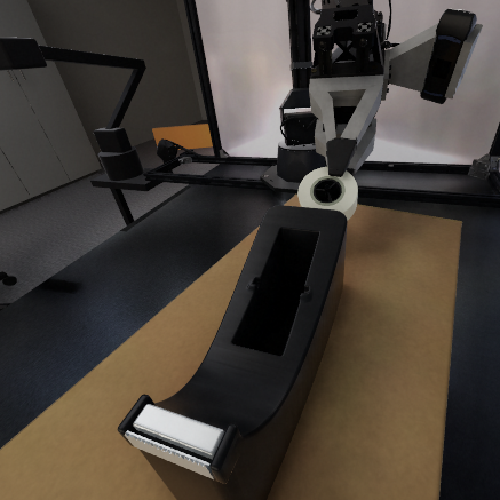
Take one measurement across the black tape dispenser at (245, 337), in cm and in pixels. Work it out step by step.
Physical span ≈ 15.1 cm
Opposite edges: (176, 499), (302, 207)
Span in the image = √((302 − 176)² + (499 − 207)²) = 318 px
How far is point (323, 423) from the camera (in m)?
0.136
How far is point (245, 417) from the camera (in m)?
0.098
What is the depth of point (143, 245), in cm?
52.0
